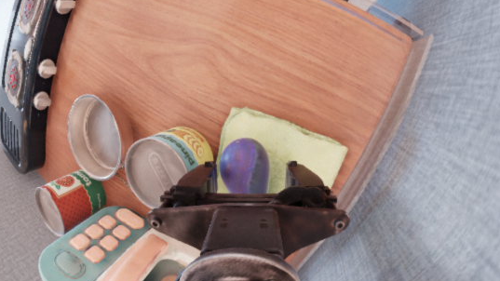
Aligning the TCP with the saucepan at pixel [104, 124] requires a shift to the left.
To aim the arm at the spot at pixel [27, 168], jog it thirty-seven centimetres left and four centimetres down.
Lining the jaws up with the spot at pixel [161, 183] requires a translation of eight centimetres left and one centimetre down.
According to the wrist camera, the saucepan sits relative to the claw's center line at three centimetres up.
